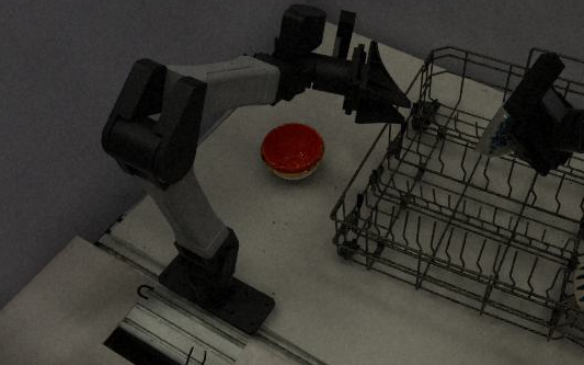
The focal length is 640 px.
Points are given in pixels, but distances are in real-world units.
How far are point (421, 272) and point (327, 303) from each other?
0.562ft

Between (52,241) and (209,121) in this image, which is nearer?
(52,241)

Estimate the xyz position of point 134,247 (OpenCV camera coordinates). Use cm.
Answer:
(-27.8, 11.7, 118.2)

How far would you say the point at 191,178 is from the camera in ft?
2.773

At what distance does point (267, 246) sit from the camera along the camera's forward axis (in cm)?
115.2

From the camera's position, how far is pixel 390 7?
1.385 metres

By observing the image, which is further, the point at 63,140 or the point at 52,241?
the point at 52,241

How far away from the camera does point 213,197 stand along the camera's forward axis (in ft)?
4.045

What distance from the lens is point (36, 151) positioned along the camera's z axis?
1050mm

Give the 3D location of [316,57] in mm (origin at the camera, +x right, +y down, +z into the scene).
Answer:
(40, -196, 1014)

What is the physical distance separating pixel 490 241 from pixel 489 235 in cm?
1.4

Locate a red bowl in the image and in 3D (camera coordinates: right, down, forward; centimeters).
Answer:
(281, 148), at (-1.8, -6.5, 125.1)

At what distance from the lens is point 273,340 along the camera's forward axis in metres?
1.059

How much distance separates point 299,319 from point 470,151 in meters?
0.481

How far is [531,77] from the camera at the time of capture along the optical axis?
0.777 meters

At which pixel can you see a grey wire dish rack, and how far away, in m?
(351, 246), 1.084 m

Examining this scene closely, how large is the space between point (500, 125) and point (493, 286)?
0.273 meters

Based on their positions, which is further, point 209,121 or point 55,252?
point 209,121

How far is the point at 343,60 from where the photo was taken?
39.66 inches
